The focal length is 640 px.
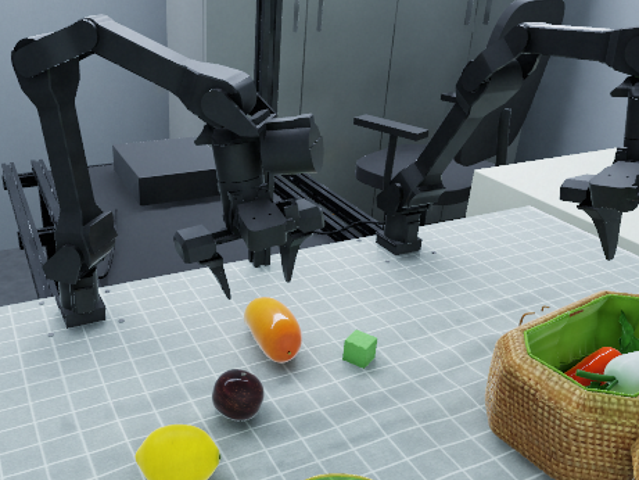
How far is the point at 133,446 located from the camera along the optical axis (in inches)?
28.20

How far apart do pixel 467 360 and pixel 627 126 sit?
363mm

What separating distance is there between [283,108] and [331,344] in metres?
1.70

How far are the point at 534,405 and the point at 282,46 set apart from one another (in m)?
1.92

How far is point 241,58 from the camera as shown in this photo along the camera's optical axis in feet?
7.63

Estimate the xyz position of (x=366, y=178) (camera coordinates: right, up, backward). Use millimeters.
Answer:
(172, 234, -2471)

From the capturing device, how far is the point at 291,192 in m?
1.50

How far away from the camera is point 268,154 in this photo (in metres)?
0.74

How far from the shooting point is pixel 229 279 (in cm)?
108.6

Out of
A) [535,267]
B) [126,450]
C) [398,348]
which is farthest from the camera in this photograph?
[535,267]

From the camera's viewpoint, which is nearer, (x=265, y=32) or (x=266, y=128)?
(x=266, y=128)

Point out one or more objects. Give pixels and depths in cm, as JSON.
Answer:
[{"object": "green cube block", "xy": [363, 346], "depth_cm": 88.2}, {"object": "orange mango", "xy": [280, 332], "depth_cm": 86.1}, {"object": "dark purple fruit", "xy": [236, 404], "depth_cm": 74.4}, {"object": "yellow lemon", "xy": [179, 446], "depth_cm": 64.1}]

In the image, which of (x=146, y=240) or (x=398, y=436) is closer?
(x=398, y=436)

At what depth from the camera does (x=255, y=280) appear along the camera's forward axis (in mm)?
1089

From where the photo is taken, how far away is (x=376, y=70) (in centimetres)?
264.1

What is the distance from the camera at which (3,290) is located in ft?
7.78

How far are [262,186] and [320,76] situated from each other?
184.2cm

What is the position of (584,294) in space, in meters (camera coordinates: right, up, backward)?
(0.437, -0.091, -1.138)
